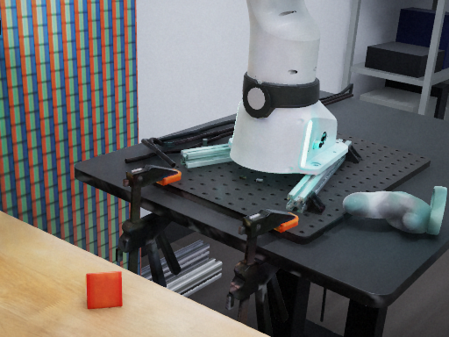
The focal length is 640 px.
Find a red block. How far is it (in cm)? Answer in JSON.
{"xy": [96, 283], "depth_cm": 69.6}
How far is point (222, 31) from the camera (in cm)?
231.2
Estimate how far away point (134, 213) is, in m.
0.994
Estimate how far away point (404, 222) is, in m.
0.906
